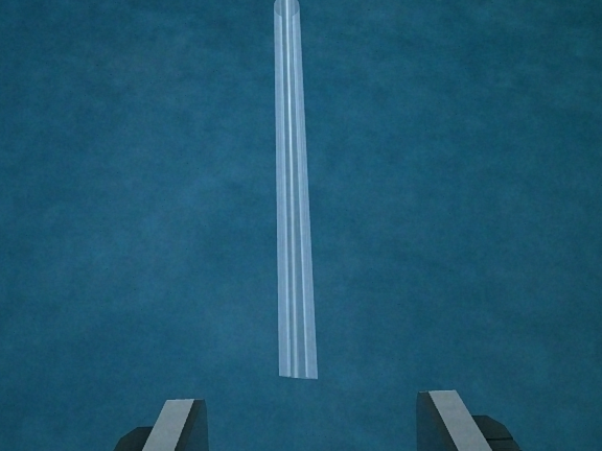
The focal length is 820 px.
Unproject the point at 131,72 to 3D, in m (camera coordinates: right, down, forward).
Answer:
(-0.068, -0.061, 0.331)

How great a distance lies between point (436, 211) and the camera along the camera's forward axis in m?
0.279

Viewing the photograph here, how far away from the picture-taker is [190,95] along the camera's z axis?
321mm

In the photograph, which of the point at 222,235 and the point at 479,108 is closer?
the point at 222,235

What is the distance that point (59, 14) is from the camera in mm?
358

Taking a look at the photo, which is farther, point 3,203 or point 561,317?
point 3,203

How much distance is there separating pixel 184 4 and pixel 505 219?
175mm

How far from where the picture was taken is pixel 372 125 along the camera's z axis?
307 mm

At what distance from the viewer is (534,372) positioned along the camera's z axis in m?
0.237

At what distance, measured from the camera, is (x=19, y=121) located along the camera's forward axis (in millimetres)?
313

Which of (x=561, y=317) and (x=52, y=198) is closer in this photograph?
(x=561, y=317)

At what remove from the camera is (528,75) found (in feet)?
1.064

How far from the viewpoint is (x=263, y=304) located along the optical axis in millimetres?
255

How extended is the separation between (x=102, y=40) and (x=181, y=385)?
172 millimetres

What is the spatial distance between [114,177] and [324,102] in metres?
0.085

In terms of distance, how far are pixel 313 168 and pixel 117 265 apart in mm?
77

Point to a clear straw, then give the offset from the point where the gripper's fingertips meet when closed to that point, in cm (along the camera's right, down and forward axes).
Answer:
[287, 204], offset (-0.7, -4.9, 12.0)

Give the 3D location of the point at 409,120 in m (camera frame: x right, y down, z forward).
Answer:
(0.041, -0.039, 0.309)
